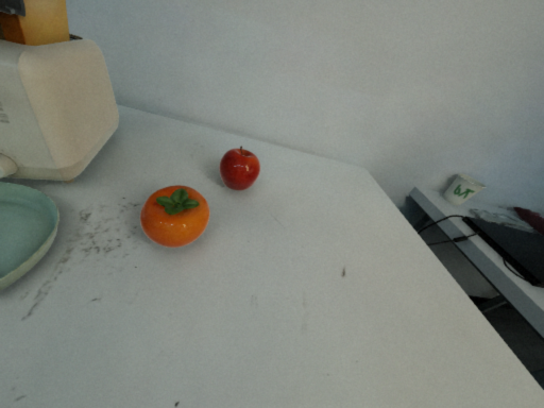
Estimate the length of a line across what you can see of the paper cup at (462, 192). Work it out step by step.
Actual size ≈ 11.7 cm
Endpoints: (454, 205), (474, 178)
Apparent size = √((474 - 454)² + (205 - 178)²) = 34 px
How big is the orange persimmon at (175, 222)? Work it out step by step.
Actual size ≈ 8.4 cm
Endpoints: (175, 184), (175, 247)
Apparent size = 247 - 184 = 63 px
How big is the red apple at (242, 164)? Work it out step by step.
Actual size ≈ 7.9 cm
Endpoints: (224, 183), (253, 154)
Apparent size = √((253 - 224)² + (183 - 154)²) = 41 px
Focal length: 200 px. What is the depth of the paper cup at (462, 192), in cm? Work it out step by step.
Depth = focal length · actual size / apparent size = 200 · 11.7 / 34 = 68.8 cm
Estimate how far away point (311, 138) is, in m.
0.622
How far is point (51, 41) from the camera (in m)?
0.256
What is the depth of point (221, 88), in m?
0.531
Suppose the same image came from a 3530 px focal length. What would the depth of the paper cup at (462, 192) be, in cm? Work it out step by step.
Depth = focal length · actual size / apparent size = 3530 · 11.7 / 34 = 1214.7 cm
